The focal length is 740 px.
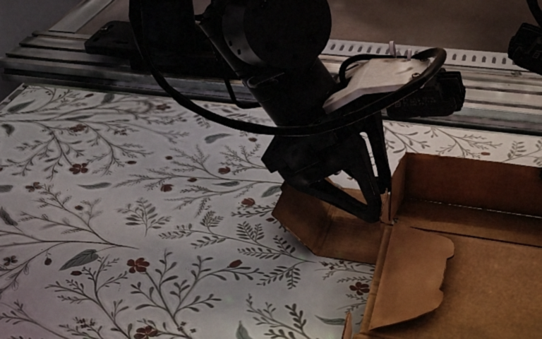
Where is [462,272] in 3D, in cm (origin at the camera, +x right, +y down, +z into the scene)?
(13.3, 7.1, 51.2)

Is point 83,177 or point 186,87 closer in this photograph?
point 83,177

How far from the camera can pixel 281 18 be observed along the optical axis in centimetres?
45.2

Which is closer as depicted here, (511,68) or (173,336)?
(173,336)

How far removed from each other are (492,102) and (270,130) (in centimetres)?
39.6

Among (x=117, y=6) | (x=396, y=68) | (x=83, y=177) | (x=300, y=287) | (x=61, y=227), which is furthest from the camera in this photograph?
(x=117, y=6)

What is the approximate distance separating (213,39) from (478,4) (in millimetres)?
558

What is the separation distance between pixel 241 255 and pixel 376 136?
14.5 centimetres

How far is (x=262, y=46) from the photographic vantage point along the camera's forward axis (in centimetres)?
45.2

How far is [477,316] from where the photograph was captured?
49.0 cm

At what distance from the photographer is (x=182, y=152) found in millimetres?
734

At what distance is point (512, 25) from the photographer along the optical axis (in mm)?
922

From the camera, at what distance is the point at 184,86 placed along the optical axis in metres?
0.863

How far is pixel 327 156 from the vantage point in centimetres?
54.1

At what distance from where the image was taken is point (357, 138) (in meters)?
0.540

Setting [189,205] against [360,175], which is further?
[189,205]

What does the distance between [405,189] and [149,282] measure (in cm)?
23.1

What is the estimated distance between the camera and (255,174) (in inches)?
27.38

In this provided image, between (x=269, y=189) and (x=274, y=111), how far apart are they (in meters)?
0.139

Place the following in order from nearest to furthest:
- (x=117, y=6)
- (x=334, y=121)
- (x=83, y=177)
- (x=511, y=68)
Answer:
(x=334, y=121) < (x=83, y=177) < (x=511, y=68) < (x=117, y=6)

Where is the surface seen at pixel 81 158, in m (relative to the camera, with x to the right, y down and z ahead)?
(-0.188, -0.011, 0.736)

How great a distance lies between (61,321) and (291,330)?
17.4 cm

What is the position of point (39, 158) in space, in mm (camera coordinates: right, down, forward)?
(-232, -11, 740)
